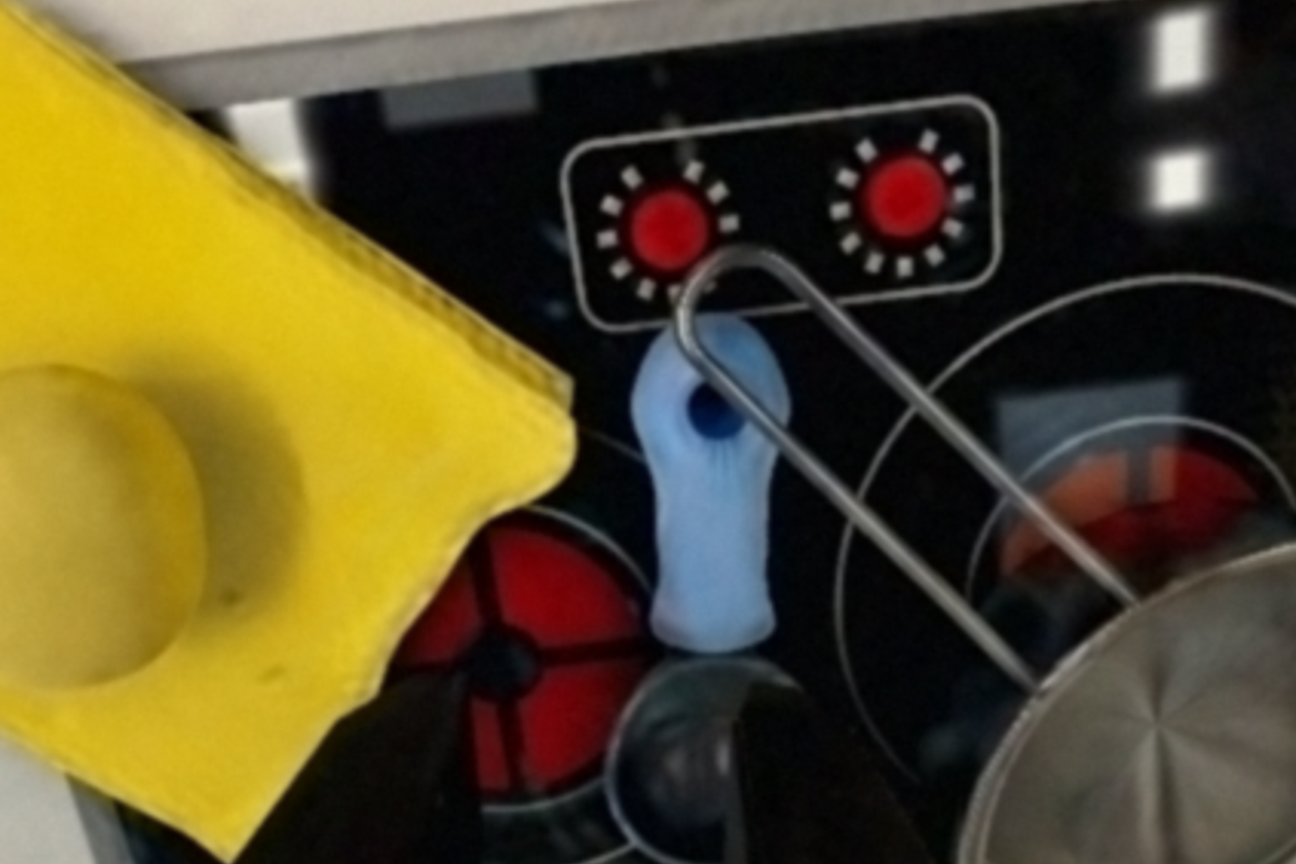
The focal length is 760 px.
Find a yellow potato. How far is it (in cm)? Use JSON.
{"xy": [47, 589], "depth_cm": 8.7}
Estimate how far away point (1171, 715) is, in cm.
13.9
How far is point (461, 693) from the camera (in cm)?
7.5
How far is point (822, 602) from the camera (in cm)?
13.4
